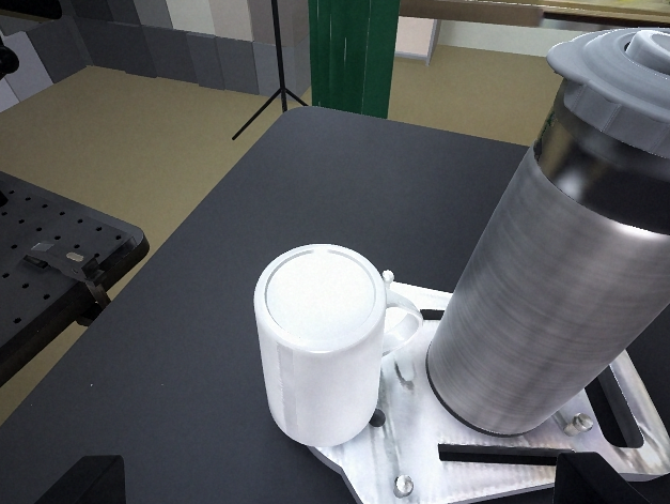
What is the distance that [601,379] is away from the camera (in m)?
0.315

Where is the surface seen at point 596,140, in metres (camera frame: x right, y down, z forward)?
(0.087, -0.037, 0.126)

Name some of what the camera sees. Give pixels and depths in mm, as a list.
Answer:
- white mug [347,337]: 177 mm

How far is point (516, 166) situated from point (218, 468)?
1.639 feet

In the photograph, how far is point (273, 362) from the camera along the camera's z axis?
19.8cm

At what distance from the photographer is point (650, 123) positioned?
0.355 feet

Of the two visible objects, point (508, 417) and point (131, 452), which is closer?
point (508, 417)

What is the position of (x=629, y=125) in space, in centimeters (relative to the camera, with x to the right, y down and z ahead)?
(8.8, -3.8, 11.2)

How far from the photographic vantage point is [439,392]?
27.8cm

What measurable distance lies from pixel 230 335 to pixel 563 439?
0.274 meters

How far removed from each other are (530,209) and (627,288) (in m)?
0.047

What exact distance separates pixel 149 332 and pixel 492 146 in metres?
0.507

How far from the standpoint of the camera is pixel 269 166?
51.5cm

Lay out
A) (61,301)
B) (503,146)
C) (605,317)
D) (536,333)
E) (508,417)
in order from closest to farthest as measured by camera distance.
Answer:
(605,317) → (536,333) → (508,417) → (61,301) → (503,146)

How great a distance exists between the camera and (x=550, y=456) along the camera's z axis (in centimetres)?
27.7

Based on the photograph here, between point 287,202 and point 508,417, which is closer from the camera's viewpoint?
point 508,417

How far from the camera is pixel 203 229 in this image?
432 millimetres

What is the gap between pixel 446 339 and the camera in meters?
0.252
